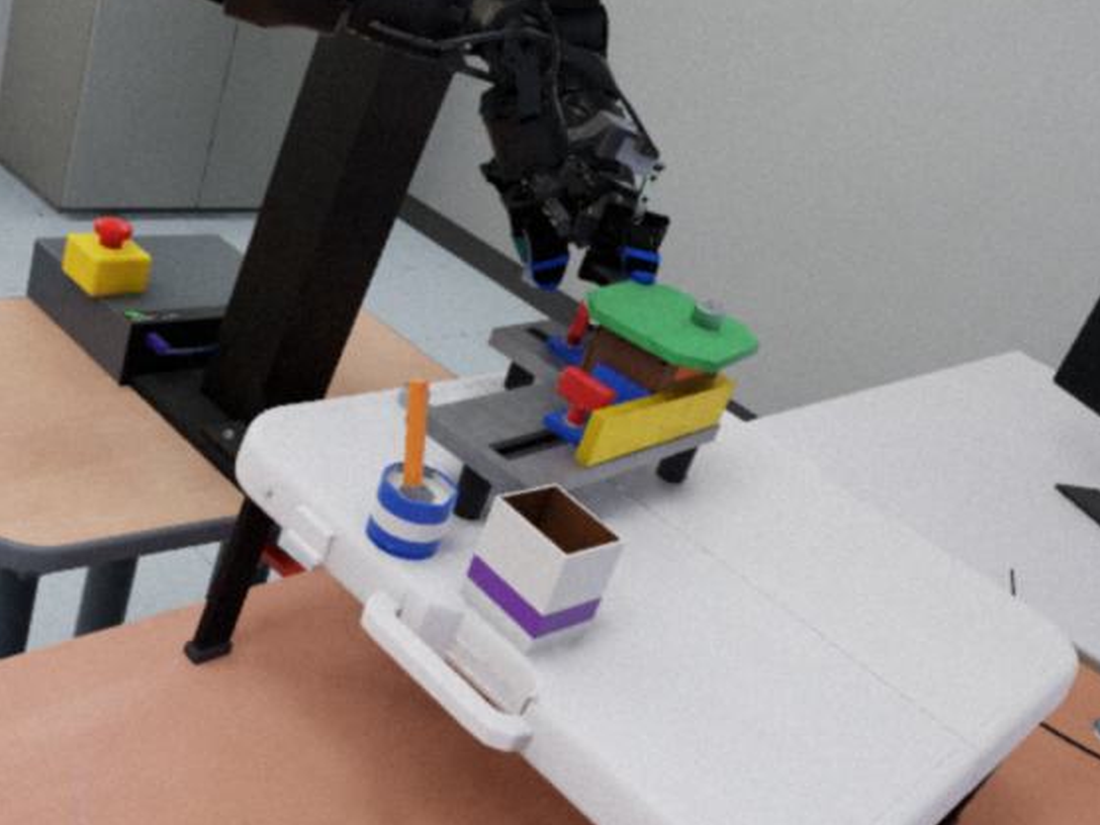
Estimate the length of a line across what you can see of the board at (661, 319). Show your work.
True size ≈ 12.5 cm
Opposite edges: (599, 287), (739, 360)
Apparent size = √((739 - 599)² + (360 - 287)²) = 158 px
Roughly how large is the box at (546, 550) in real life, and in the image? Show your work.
True size ≈ 9.9 cm
Opposite edges: (508, 640), (570, 496)
Apparent size = √((570 - 508)² + (640 - 496)²) = 157 px
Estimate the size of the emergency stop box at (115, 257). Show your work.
True size ≈ 9.1 cm
Opposite edges: (63, 257), (150, 257)
Apparent size = 150 - 63 = 87 px
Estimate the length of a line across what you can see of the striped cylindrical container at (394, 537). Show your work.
True size ≈ 5.2 cm
Opposite edges: (373, 498), (449, 523)
Apparent size = √((449 - 373)² + (523 - 498)²) = 80 px
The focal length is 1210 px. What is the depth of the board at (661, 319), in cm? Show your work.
Depth = focal length × true size / apparent size = 1210 × 12.5 / 158 = 95.7 cm
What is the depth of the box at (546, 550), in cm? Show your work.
Depth = focal length × true size / apparent size = 1210 × 9.9 / 157 = 76.3 cm
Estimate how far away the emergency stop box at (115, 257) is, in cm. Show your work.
Depth = focal length × true size / apparent size = 1210 × 9.1 / 87 = 126.6 cm
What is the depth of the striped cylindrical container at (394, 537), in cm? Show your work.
Depth = focal length × true size / apparent size = 1210 × 5.2 / 80 = 78.7 cm
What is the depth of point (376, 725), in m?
0.975
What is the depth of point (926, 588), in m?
0.998
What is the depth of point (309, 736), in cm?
93.9
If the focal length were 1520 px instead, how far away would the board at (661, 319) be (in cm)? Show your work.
Depth = focal length × true size / apparent size = 1520 × 12.5 / 158 = 120.3 cm
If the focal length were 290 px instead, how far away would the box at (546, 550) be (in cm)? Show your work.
Depth = focal length × true size / apparent size = 290 × 9.9 / 157 = 18.3 cm
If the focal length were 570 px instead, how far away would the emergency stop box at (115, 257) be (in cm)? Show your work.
Depth = focal length × true size / apparent size = 570 × 9.1 / 87 = 59.6 cm
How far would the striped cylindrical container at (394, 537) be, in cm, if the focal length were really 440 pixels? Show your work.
Depth = focal length × true size / apparent size = 440 × 5.2 / 80 = 28.6 cm
